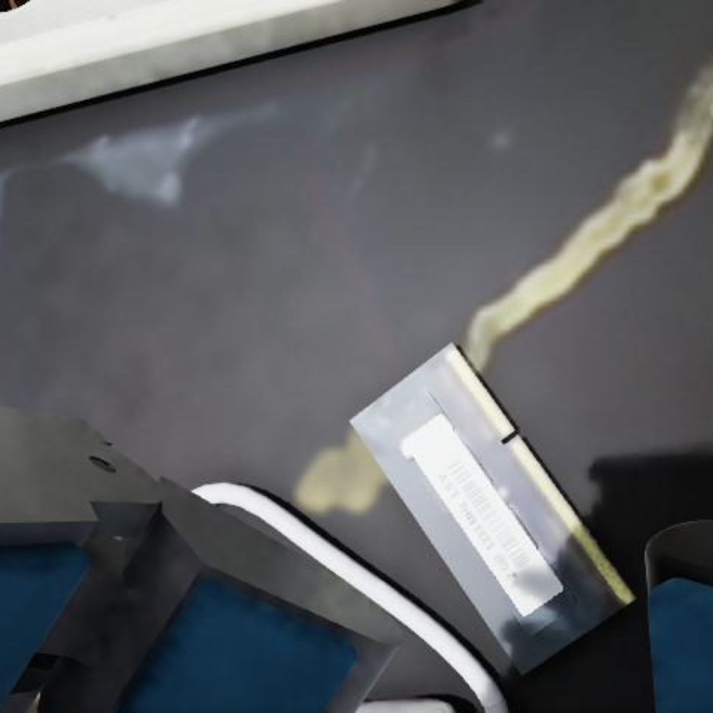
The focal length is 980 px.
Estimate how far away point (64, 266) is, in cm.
25.3
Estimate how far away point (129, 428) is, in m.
0.24
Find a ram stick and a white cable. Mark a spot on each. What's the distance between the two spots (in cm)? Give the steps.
Ram stick: at (496, 565), depth ≈ 21.4 cm
White cable: at (389, 602), depth ≈ 21.7 cm
Difference across the image ≈ 2.5 cm
Depth difference = 21.7 - 21.4 = 0.3 cm
Straight-line distance = √(difference across the image² + depth difference²) = √(2.5² + 0.3²) = 2.5 cm
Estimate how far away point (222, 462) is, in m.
0.24
